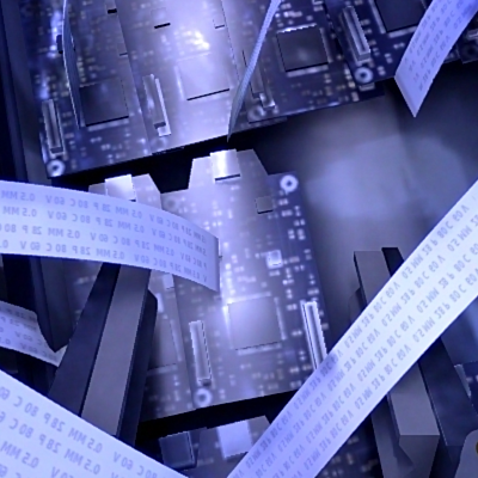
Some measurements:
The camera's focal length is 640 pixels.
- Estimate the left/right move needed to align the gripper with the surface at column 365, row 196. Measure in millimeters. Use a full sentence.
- Taken left-right from the claw, the surface at column 365, row 196 is located 34 mm right.
